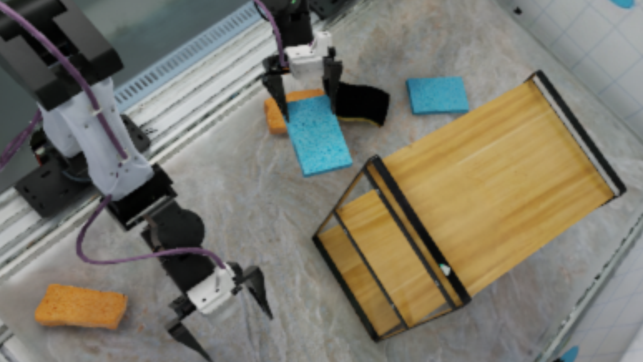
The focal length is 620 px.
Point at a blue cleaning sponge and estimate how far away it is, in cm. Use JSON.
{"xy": [321, 141], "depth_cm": 92.7}
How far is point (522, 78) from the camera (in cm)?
131.7
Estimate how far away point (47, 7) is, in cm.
63.2
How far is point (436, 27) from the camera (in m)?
1.300
